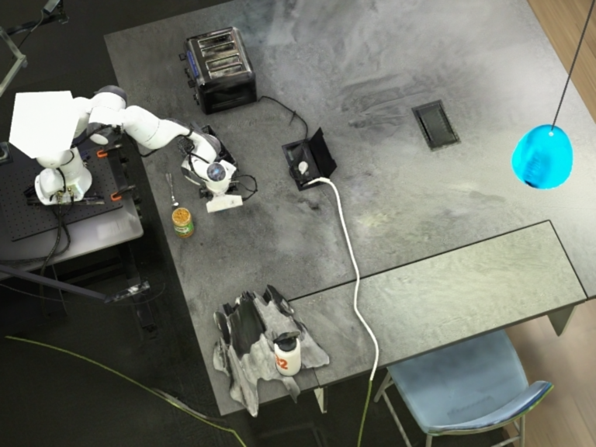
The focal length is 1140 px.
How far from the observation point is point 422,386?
450.9cm

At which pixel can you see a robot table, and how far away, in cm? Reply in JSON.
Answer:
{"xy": [119, 219], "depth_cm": 451.5}

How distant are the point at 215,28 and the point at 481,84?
1.17m

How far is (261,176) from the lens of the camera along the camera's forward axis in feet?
15.08

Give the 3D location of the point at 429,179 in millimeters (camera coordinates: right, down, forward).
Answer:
(528, -176, 4575)

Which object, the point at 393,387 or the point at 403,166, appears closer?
the point at 403,166

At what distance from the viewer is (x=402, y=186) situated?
4563 millimetres

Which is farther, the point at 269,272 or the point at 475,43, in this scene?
the point at 475,43

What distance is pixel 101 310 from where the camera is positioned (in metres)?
5.38

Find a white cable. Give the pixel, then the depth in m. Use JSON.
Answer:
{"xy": [375, 362], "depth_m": 4.198}

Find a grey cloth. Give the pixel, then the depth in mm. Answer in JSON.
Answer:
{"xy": [247, 353], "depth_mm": 4231}

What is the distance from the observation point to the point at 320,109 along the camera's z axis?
15.563 feet

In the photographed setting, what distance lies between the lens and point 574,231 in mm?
4452

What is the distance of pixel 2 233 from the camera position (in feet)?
14.74

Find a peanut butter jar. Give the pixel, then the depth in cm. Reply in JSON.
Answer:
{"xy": [180, 217], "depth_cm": 439.8}

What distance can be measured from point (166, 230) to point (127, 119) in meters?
0.66

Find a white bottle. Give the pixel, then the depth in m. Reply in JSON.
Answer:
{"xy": [286, 365], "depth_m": 4.097}

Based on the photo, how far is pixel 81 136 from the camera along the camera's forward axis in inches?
185.05

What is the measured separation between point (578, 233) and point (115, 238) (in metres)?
1.81

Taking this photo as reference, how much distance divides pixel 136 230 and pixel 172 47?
0.90m

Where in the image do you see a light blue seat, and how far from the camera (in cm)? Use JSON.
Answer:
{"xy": [469, 396], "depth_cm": 450.1}

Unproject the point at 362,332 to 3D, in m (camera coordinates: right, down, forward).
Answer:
(0.243, 0.409, 4.276)

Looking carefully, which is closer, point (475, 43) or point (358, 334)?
point (358, 334)
